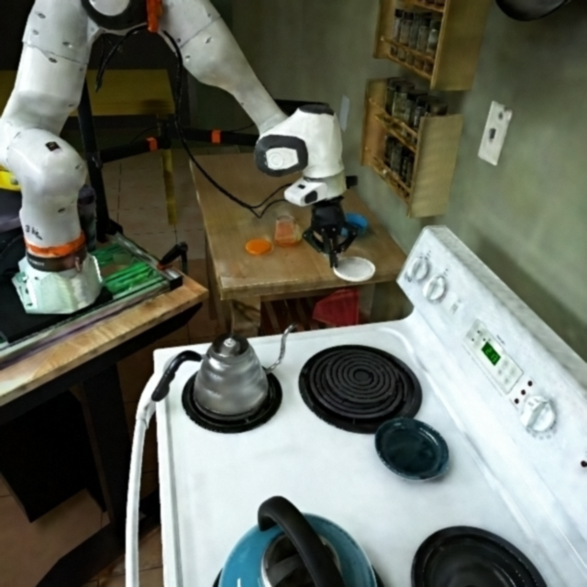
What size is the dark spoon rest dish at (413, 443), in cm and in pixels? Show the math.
True size ~ 12.7 cm
Edge pixels: (375, 448), (448, 448)
Size in the image = 448 - 375 = 73 px
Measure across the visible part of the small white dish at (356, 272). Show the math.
True size ~ 9.5 cm
Edge pixels: (333, 269), (375, 269)
Size in the image = 375 - 333 = 42 px
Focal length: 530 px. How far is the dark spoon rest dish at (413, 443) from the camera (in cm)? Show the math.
Distance from the camera = focal length * true size / size in the image = 530 * 12.7 / 73 = 92.2 cm
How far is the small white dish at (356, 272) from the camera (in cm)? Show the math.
Distance from the camera = focal length * true size / size in the image = 530 * 9.5 / 42 = 119.9 cm
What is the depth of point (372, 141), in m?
1.49
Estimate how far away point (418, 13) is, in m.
1.19
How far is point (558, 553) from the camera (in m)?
0.78
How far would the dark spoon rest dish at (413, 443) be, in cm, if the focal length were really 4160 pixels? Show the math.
Distance from the camera = focal length * true size / size in the image = 4160 * 12.7 / 73 = 723.7 cm
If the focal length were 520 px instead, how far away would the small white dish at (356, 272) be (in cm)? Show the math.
Distance from the camera = focal length * true size / size in the image = 520 * 9.5 / 42 = 117.6 cm
